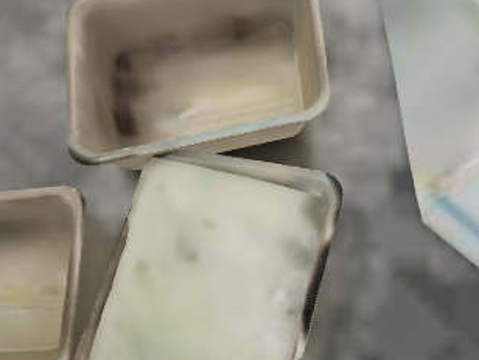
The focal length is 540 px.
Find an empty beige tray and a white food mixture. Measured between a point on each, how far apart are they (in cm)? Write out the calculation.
Empty beige tray: at (212, 38), depth ≈ 42.2 cm
White food mixture: at (209, 300), depth ≈ 32.1 cm
Offset in the image plane ≈ 19.1 cm
Depth offset = 42.2 - 32.1 = 10.1 cm
Total distance = √(offset in the image plane² + depth offset²) = √(19.1² + 10.1²) = 21.6 cm
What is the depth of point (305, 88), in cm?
38.4
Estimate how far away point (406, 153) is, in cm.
39.5
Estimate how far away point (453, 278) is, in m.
0.372
